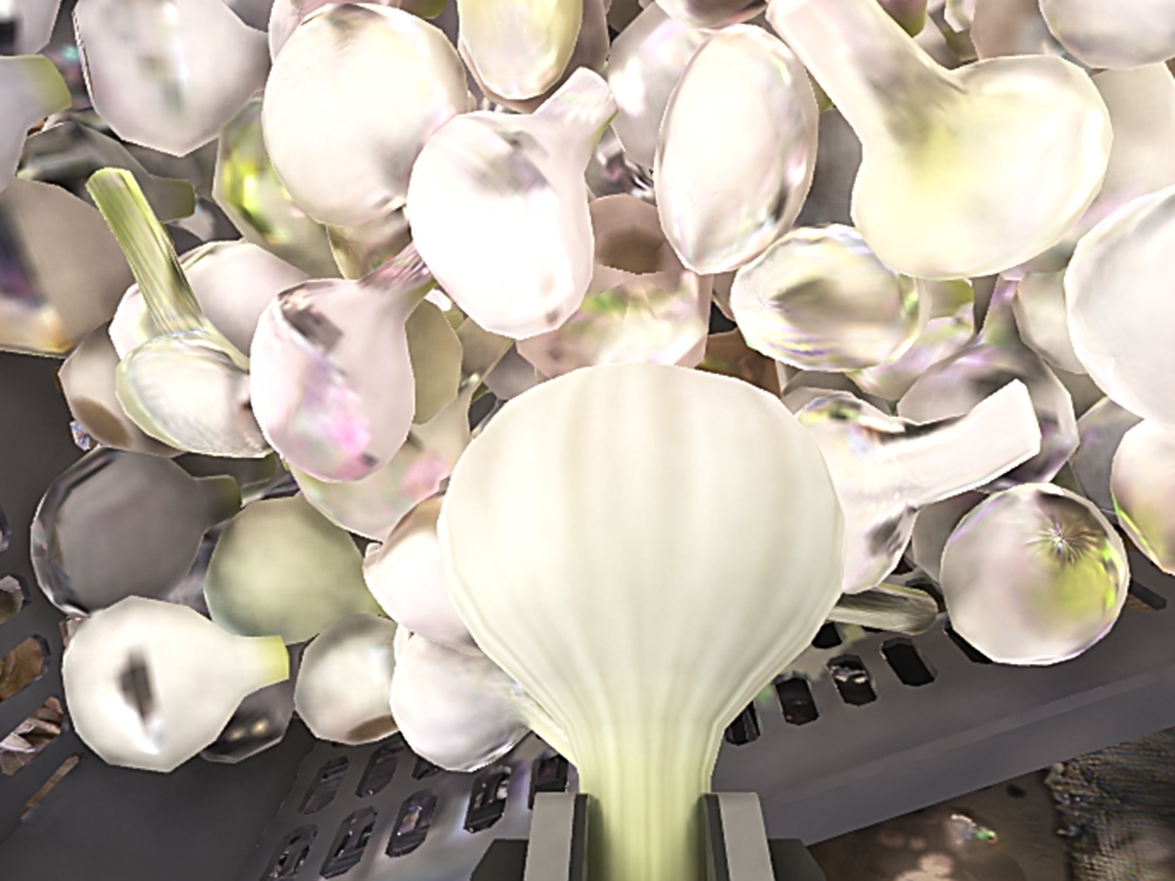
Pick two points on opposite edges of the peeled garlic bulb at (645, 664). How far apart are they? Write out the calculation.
True span: about 4.4 cm
Edges: (539, 705), (841, 591)
Span in pixels = sqrt((841 - 539)^2 + (705 - 591)^2) = 323 px
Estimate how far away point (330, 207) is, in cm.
19.3
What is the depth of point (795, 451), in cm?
11.1
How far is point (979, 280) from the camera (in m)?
0.245
